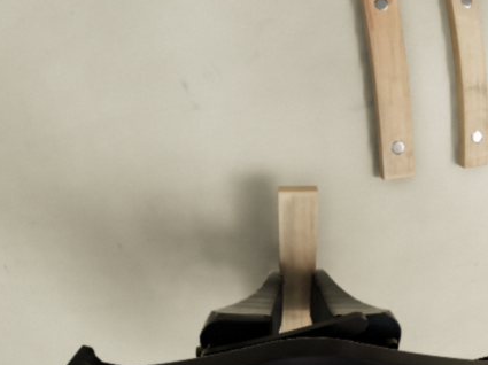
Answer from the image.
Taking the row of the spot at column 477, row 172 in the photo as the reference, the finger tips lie below it.
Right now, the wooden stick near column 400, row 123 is 102 mm from the gripper tips.
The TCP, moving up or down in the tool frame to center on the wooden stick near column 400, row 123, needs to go 87 mm up.
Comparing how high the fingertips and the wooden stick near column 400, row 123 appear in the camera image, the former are lower.
